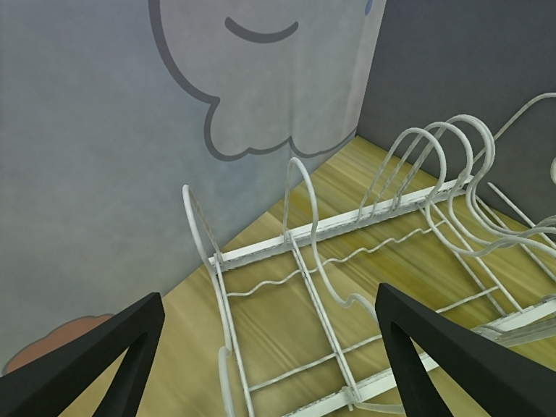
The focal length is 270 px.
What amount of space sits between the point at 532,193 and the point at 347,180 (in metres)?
0.234

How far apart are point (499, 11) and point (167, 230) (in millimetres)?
378

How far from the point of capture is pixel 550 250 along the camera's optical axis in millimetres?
148

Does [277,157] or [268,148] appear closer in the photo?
[268,148]

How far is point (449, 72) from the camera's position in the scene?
1.041 ft

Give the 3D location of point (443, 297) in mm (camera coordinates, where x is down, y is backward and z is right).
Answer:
(108, -323, 199)

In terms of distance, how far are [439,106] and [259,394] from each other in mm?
402

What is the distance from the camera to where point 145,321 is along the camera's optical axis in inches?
3.78

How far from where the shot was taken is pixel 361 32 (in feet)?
1.018

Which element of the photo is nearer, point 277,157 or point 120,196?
point 120,196

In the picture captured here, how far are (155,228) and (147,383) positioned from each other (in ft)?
0.525

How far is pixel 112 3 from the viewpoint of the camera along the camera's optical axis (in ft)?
0.422

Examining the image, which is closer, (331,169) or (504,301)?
(504,301)

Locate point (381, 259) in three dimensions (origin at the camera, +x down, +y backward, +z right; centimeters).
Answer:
(6.7, -35.0, 13.6)

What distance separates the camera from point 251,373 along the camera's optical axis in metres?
0.274

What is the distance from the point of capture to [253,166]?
298 mm

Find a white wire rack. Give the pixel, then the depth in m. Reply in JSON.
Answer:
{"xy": [515, 331], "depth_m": 0.225}

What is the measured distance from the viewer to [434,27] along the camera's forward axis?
0.977 ft
